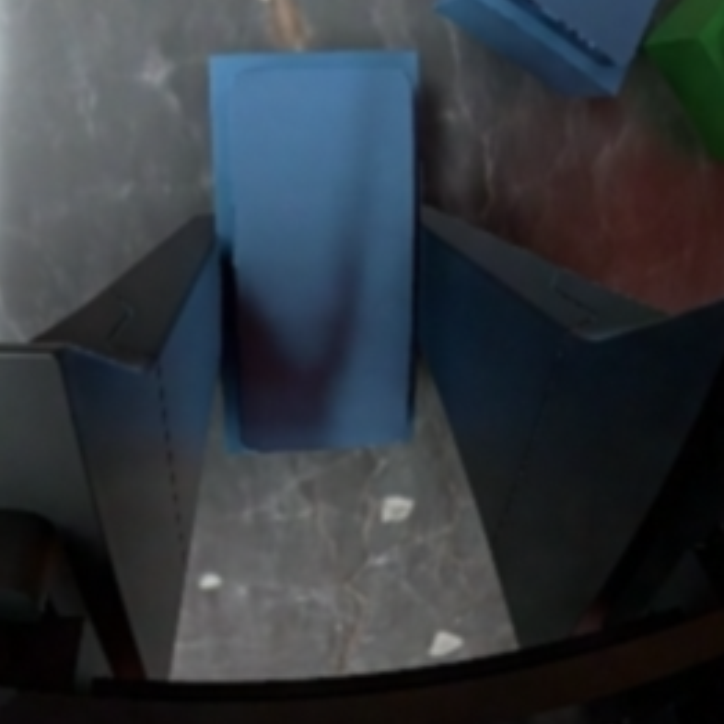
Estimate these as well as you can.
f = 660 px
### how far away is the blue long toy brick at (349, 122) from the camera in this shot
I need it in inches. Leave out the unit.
3.5

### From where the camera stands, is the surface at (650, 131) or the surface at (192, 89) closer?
surface at (192, 89)

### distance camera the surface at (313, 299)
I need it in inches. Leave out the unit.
3.8

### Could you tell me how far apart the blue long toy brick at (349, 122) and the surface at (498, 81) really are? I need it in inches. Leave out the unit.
1.7

